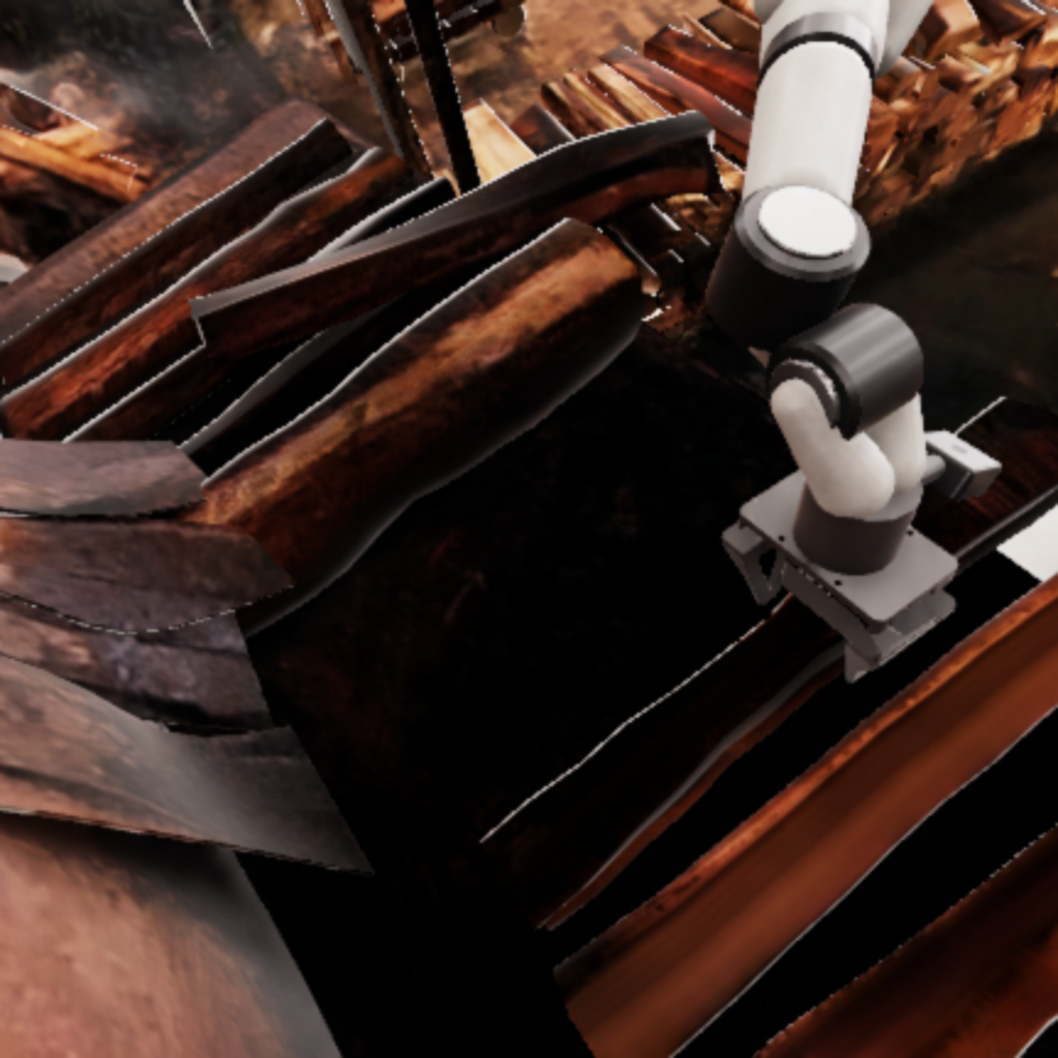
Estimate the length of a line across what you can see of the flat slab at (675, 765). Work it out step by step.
True size ≈ 6.3 cm
Edges: (635, 715), (700, 796)
Size in the image = √((700 - 635)² + (796 - 715)²) = 104 px
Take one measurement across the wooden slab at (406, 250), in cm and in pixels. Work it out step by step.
True size ≈ 49.0 cm
Edges: (196, 323), (712, 144)
Size in the image = √((712 - 196)² + (323 - 144)²) = 546 px
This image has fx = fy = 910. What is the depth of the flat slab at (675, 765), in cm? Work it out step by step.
Distance = focal length · true size / size in the image = 910 · 6.3 / 104 = 55.1 cm
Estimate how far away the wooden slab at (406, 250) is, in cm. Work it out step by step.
Distance = focal length · true size / size in the image = 910 · 49.0 / 546 = 81.7 cm
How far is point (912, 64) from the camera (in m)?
1.442
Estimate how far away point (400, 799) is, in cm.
61.9
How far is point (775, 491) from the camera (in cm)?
53.7
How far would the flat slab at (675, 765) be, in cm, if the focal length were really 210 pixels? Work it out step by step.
Distance = focal length · true size / size in the image = 210 · 6.3 / 104 = 12.7 cm
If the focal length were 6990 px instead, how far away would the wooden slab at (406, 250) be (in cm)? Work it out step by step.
Distance = focal length · true size / size in the image = 6990 · 49.0 / 546 = 627.3 cm
